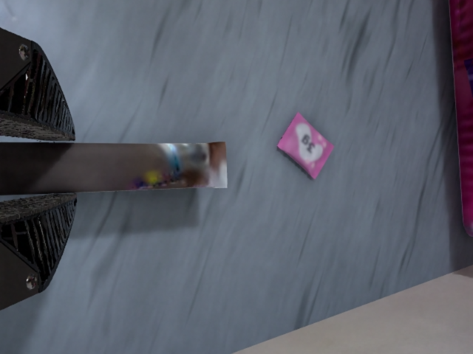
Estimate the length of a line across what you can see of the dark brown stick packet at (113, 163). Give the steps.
Real span ≈ 2.0 cm
Edge pixels: (113, 143), (113, 190)
Span in the image = 190 - 143 = 47 px
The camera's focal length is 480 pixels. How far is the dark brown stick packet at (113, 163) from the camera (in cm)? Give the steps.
Distance from the camera = focal length × real span / span in the image = 480 × 2.0 / 47 = 20.4 cm
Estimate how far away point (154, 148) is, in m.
0.209
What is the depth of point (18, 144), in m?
0.184
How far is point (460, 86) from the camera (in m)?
0.351
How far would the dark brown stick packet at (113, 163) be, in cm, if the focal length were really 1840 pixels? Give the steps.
Distance from the camera = focal length × real span / span in the image = 1840 × 2.0 / 47 = 78.3 cm
